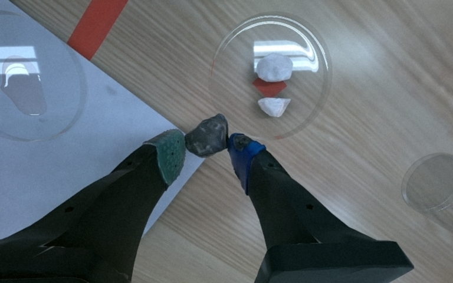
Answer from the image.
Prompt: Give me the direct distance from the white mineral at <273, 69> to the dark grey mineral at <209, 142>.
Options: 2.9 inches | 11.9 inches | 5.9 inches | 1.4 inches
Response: 2.9 inches

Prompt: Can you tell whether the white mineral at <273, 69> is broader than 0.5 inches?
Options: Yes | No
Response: Yes

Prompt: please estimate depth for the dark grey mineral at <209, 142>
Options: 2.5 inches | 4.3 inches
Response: 4.3 inches

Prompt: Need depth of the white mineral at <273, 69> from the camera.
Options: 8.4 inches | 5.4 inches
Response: 5.4 inches

